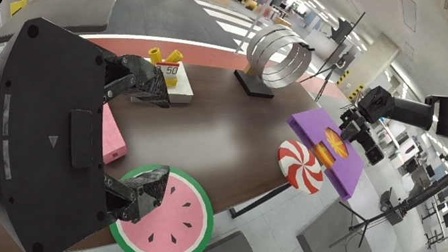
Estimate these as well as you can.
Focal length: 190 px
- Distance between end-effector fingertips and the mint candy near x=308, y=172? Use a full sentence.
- The Euclidean distance from the gripper fingertips to the mint candy near x=308, y=172 is 30.1 cm.
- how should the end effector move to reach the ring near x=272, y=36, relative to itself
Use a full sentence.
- To bring the fingertips to the ring near x=272, y=36, the gripper must move 14.0 cm right, 21.3 cm up and 17.0 cm forward.
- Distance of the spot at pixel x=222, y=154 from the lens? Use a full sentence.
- Along the camera's viewing axis, the spot at pixel x=222, y=154 is 30.3 cm out.
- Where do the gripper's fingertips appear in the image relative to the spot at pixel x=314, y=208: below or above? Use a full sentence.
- In the image, the gripper's fingertips are above the spot at pixel x=314, y=208.
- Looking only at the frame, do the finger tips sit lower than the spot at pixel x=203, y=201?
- No.
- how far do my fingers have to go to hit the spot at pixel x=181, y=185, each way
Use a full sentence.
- Seen from the gripper's frame, the fingertips reach the spot at pixel x=181, y=185 by moving 0.1 cm right, 6.3 cm down and 3.1 cm forward.
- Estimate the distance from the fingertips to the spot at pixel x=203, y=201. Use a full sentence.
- The gap from the gripper tips to the spot at pixel x=203, y=201 is around 9.6 cm.
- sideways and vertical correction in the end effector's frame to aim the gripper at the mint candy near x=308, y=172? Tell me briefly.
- Move 21.6 cm right and 7.9 cm down.
